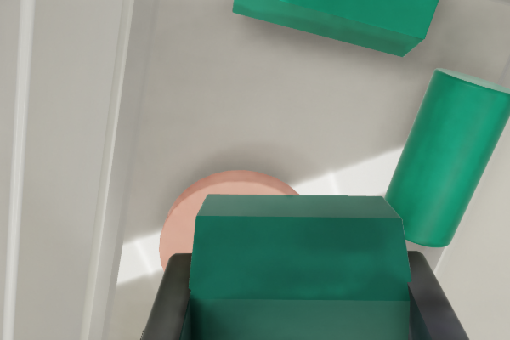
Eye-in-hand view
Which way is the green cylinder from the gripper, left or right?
right
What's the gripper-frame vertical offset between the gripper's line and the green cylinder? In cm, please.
up by 1.1 cm
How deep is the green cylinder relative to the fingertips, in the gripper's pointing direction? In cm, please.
6.6 cm
